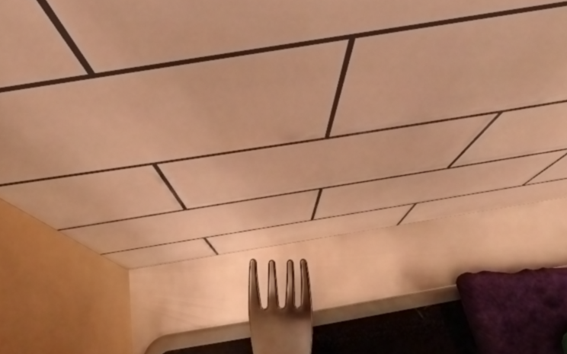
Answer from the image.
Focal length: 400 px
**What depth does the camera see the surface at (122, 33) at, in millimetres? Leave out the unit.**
68

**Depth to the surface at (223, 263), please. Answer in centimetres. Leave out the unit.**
20.8

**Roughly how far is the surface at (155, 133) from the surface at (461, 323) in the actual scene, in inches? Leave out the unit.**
6.8

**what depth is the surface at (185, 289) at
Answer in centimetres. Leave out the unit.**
20.2

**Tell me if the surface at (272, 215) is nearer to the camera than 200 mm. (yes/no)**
Yes.

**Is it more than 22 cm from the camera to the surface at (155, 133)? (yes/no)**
No.

